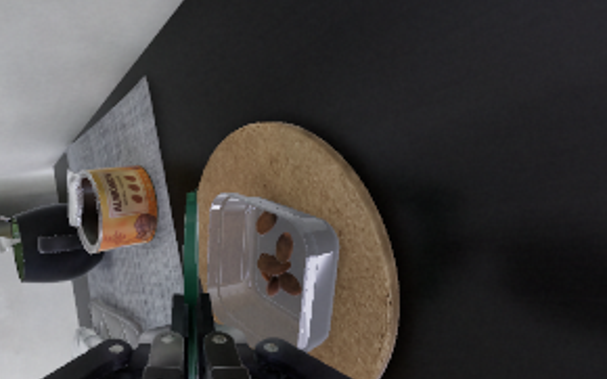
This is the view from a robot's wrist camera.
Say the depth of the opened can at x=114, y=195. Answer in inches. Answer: 15.1 inches.
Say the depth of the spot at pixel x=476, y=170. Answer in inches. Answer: 8.1 inches.
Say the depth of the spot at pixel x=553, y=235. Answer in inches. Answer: 7.5 inches.
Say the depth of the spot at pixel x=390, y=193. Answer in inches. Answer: 9.2 inches.
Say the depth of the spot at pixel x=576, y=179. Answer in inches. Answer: 7.2 inches.
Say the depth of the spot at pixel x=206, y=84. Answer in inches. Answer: 13.2 inches.
